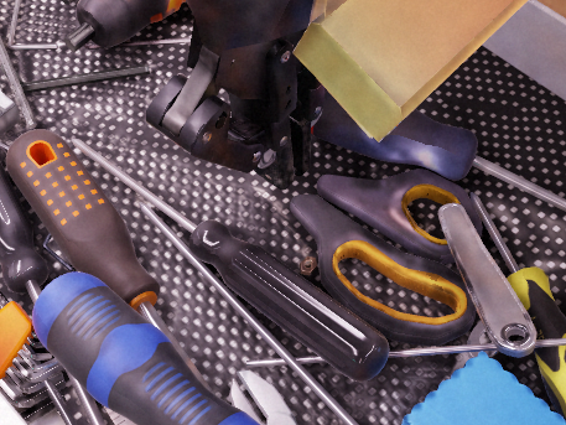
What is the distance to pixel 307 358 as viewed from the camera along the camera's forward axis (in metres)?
0.413

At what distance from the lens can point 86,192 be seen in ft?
1.437

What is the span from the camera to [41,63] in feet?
1.709

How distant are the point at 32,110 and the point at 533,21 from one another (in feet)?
0.834

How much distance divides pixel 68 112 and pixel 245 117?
122 mm

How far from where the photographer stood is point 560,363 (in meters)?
0.391

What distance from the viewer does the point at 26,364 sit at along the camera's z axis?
16.10 inches

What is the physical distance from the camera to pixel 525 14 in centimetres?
40.3

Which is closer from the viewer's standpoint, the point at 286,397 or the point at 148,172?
the point at 286,397

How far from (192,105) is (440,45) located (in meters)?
0.119

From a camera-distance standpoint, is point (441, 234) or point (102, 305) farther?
point (441, 234)

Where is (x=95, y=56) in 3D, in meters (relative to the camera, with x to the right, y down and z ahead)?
(-0.101, -0.084, 0.523)

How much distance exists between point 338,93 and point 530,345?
0.155 m

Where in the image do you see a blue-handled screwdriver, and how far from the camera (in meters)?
[145, 369], 0.377 meters

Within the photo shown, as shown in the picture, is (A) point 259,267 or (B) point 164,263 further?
(B) point 164,263

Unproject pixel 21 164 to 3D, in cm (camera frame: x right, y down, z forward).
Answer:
(-12.0, -2.2, 44.6)

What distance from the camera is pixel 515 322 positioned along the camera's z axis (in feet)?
1.299

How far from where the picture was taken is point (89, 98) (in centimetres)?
50.6
